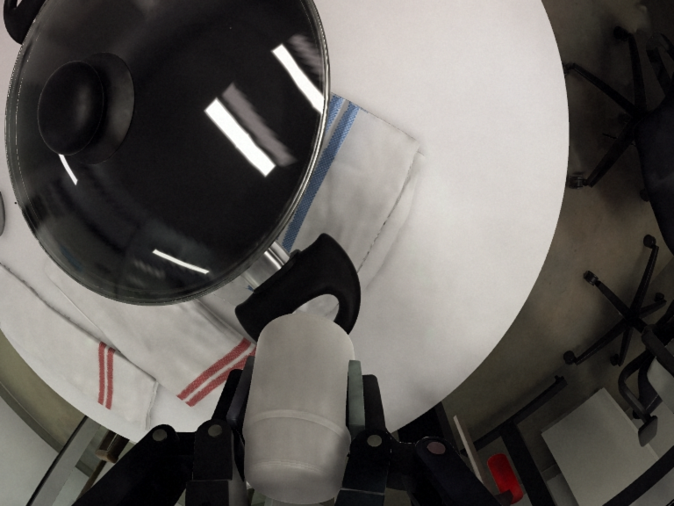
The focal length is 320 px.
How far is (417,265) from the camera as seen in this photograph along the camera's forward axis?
0.29 metres

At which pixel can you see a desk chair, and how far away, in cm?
(651, 393), 68.8 cm

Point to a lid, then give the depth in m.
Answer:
(158,201), 0.141 m

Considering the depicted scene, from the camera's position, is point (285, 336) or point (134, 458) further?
point (285, 336)

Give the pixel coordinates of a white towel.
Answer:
[96,357]

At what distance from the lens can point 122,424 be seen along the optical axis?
391 millimetres

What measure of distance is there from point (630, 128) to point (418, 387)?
1.16 metres

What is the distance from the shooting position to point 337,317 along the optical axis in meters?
0.18

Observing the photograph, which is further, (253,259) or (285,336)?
(253,259)

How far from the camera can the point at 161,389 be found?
353 mm

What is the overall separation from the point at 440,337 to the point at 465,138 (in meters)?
0.20

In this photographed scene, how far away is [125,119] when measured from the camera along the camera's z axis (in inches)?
4.73

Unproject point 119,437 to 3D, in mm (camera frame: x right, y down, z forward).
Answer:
(-678, 577, 727)

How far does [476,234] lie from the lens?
0.28 metres

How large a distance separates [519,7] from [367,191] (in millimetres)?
233

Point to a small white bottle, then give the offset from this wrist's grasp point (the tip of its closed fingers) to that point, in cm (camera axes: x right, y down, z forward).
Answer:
(299, 385), offset (0.2, -0.7, -3.4)

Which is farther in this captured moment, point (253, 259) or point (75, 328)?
point (75, 328)

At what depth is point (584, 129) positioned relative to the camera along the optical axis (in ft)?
2.80

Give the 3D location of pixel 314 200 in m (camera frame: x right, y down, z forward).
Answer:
(-0.019, -0.043, 0.263)

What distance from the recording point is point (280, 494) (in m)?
0.08

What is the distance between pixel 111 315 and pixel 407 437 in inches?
18.30
